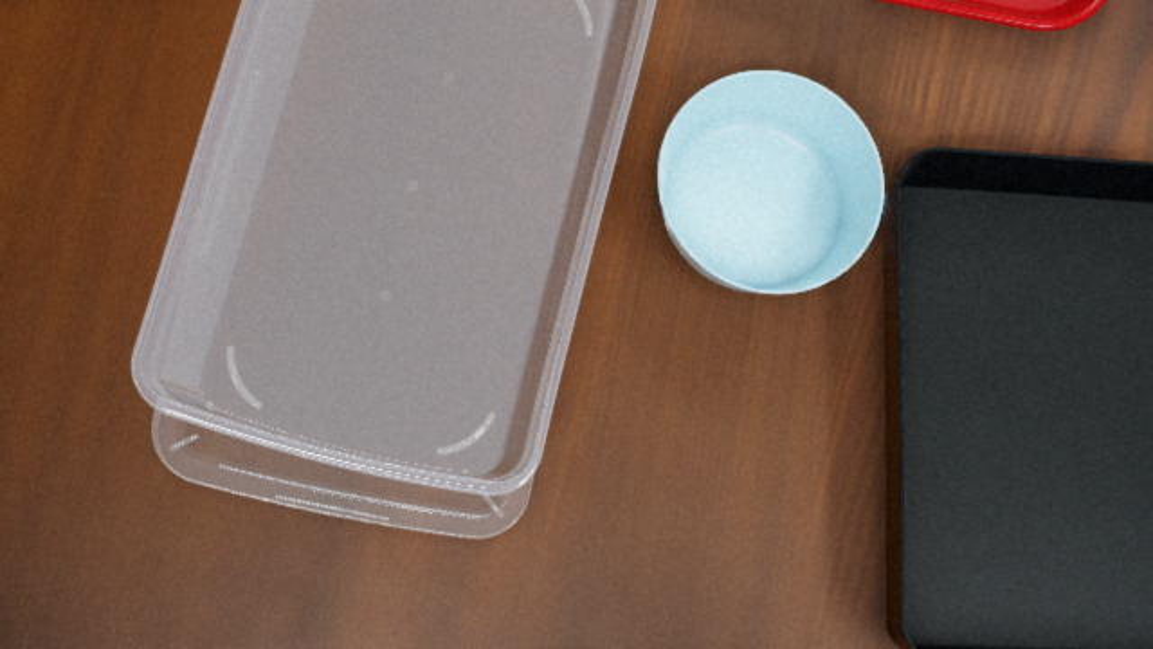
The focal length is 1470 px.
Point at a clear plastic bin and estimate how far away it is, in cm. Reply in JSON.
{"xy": [354, 246], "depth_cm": 75.5}
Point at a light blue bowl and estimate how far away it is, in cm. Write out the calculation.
Pixel: (789, 141)
Endpoints: (658, 182), (884, 182)
Size in the image = 884 - 658 = 226 px
Actual size ≈ 11.8 cm
Distance from the camera = focal length × actual size / size in the image = 1470 × 11.8 / 226 = 76.8 cm
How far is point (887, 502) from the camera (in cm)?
76.8
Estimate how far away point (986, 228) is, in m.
0.81
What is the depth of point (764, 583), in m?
0.76
